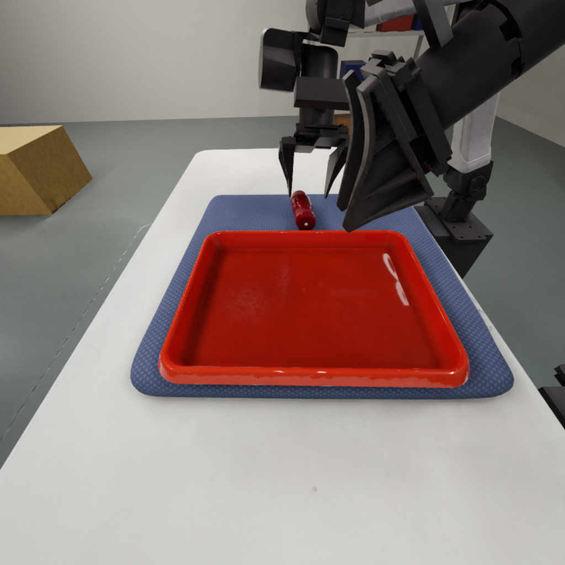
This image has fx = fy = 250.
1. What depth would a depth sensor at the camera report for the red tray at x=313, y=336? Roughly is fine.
13 in
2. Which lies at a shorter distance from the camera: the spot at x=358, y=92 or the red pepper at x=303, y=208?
the spot at x=358, y=92
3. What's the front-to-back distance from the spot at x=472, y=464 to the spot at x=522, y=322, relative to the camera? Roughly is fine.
39 in
